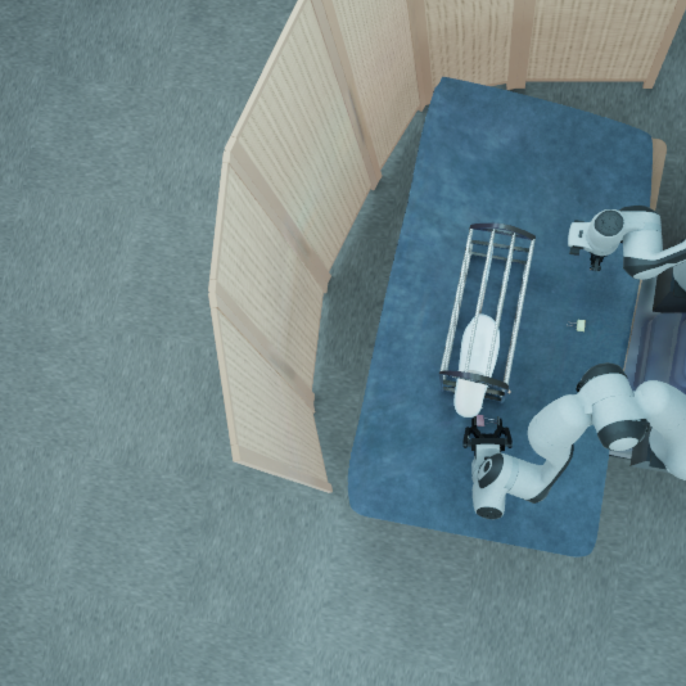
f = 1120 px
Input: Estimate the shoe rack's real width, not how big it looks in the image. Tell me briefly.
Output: Just about 0.2 m.
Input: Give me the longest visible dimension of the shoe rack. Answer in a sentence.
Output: It's about 0.4 m long.
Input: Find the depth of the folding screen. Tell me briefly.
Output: Roughly 3.2 m from the viewpoint.
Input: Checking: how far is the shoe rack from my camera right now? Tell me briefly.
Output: Around 2.9 m.
